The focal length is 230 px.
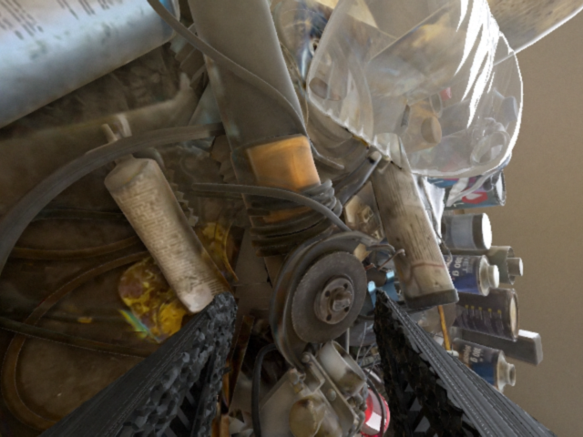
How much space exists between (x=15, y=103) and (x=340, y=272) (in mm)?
234

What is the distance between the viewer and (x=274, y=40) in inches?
6.89

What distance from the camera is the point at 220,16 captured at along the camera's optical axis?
0.514ft

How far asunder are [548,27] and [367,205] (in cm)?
27.3

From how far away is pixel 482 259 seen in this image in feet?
1.51

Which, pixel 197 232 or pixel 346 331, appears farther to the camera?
pixel 346 331

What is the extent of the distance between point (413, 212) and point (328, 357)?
7.45 inches

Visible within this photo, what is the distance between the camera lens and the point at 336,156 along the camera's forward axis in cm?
29.9

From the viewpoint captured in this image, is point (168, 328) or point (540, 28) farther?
point (540, 28)

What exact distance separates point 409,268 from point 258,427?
0.20 meters

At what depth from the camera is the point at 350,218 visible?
0.979 ft

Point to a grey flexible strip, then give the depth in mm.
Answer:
(60, 177), 147 mm

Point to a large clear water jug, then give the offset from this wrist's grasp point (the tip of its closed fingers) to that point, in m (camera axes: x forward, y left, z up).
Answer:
[435, 73], offset (0.071, -0.109, 0.152)

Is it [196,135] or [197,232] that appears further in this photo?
[197,232]

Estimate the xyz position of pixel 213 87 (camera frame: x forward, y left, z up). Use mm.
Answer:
(179, 58, 100)

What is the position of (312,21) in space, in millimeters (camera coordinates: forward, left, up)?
(269, -27, 234)

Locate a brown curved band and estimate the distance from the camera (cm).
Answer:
[14, 401], 15.6 cm

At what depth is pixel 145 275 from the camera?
0.650 feet

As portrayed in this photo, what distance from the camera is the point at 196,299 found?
20.7cm

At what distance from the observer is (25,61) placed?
0.429ft
